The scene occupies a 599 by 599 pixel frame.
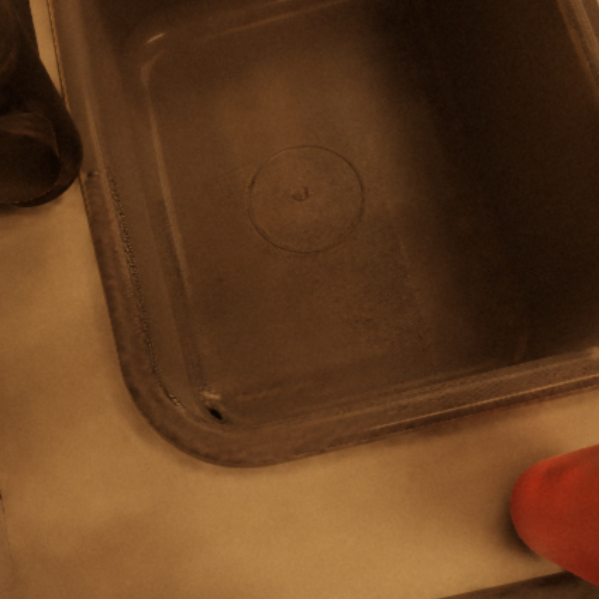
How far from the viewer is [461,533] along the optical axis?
144 mm

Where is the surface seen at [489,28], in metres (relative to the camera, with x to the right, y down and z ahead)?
(0.069, -0.100, 0.245)

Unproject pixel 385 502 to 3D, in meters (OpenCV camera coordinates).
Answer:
(0.024, 0.065, 0.145)

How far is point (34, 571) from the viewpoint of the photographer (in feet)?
0.41

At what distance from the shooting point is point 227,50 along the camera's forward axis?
28.5cm

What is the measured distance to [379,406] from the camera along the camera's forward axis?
0.495 ft

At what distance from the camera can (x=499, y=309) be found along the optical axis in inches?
9.61

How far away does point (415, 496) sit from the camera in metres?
0.15

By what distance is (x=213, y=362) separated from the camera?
0.22m

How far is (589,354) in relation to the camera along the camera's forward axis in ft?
0.53

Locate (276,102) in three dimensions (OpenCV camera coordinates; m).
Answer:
(-0.018, -0.090, 0.276)

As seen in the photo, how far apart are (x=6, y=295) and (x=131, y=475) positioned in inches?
3.04

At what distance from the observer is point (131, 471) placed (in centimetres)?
14.1
